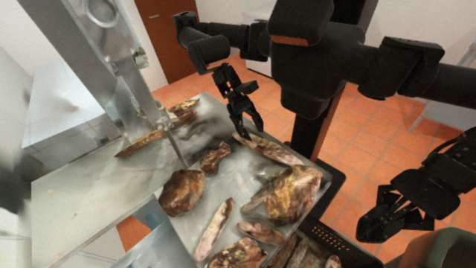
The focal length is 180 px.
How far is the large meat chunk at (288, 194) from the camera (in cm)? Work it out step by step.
True size: about 22.4 cm
Endpoints: (265, 219), (314, 167)
Size in the image = sqrt((314 - 265)^2 + (219 - 167)^2) = 71 px
Distance = focal length * true size / size in the image = 180 * 22.4 / 71 = 56.8 cm
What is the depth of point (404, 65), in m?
0.41
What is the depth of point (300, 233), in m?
0.92
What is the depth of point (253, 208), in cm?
51.6
